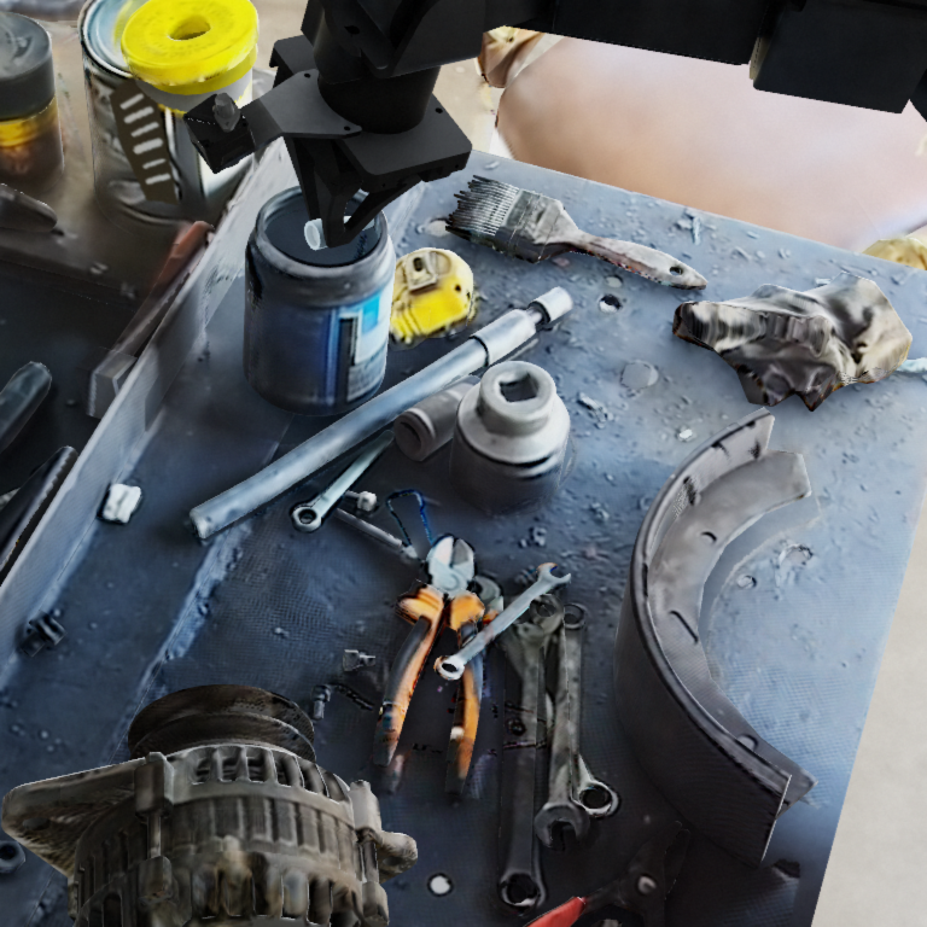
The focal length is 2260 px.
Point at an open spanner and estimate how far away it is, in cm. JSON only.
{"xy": [555, 787], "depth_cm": 116.5}
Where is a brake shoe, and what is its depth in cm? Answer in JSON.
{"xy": [664, 624], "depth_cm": 120.2}
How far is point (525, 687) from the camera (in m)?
1.21
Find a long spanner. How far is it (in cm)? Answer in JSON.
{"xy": [516, 647], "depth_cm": 122.6}
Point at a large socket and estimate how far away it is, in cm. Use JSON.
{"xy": [495, 465], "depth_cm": 126.7}
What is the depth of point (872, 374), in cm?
138.4
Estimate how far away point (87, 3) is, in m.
1.34
